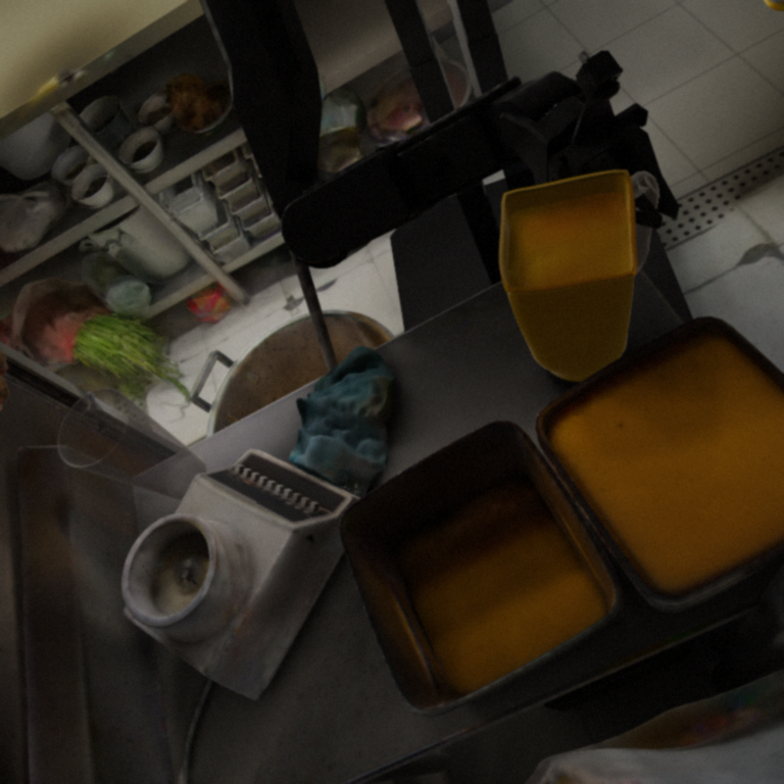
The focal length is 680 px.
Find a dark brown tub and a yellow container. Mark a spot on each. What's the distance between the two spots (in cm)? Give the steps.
Dark brown tub: pixel (645, 454), depth ≈ 56.1 cm
Yellow container: pixel (581, 266), depth ≈ 55.7 cm
Offset across the image ≈ 16.4 cm
Depth offset = 56.1 - 55.7 = 0.4 cm
Straight-line distance = sqrt(offset across the image^2 + depth offset^2) = sqrt(16.4^2 + 0.4^2) = 16.4 cm
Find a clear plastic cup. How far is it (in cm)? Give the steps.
Location: (90, 445)
Opposite edges: (108, 477), (154, 420)
Span in pixels = sqrt((154 - 108)^2 + (477 - 420)^2) = 73 px
Real span ≈ 7.7 cm
Depth = focal length * real span / span in pixels = 680 * 7.7 / 73 = 71.7 cm
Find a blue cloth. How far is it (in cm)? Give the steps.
Location: (355, 405)
Opposite edges: (300, 414), (386, 425)
Span in pixels = sqrt((386 - 300)^2 + (425 - 414)^2) = 87 px
Real span ≈ 10.0 cm
Depth = focal length * real span / span in pixels = 680 * 10.0 / 87 = 78.2 cm
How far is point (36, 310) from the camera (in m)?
2.00
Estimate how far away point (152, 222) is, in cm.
190.7
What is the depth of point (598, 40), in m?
2.15
